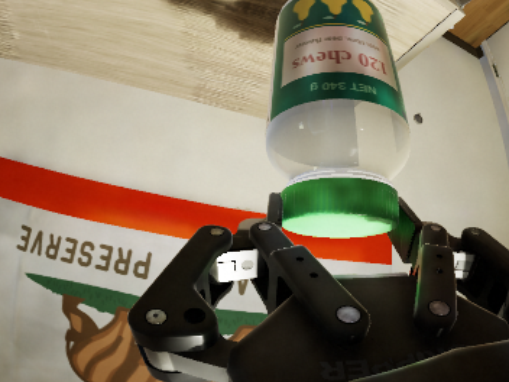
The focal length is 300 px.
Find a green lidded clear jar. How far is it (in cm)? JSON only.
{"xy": [362, 113], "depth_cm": 13.4}
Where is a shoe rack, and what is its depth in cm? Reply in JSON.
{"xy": [135, 2], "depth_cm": 25.5}
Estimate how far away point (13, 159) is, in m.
0.682
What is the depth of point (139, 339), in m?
0.061
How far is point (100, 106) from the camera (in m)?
0.851
